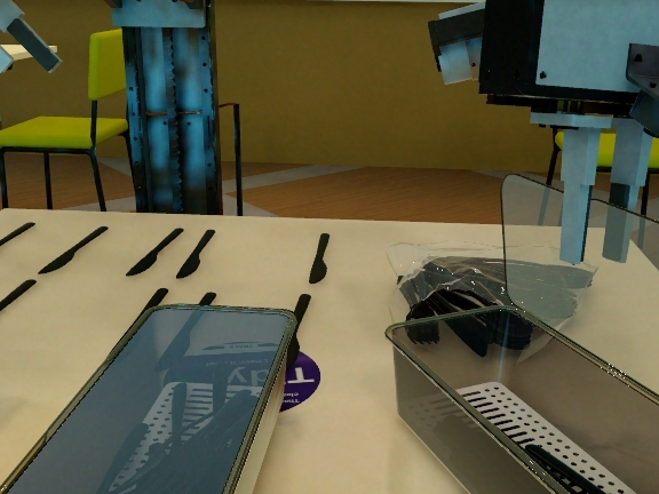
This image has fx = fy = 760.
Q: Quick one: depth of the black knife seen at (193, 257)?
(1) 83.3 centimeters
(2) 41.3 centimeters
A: (1)
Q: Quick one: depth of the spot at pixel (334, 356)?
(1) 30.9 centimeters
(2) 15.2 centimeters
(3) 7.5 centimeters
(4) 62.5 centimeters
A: (4)
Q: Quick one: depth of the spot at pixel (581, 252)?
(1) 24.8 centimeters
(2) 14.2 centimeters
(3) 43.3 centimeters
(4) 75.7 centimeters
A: (3)
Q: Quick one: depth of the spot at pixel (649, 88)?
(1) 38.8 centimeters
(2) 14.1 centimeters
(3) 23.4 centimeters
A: (1)
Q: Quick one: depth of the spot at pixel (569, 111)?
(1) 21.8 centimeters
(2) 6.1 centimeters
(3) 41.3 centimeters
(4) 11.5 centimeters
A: (3)
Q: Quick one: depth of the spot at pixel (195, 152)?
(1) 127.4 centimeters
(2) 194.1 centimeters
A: (1)
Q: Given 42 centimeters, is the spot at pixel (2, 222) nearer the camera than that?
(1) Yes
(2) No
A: (2)
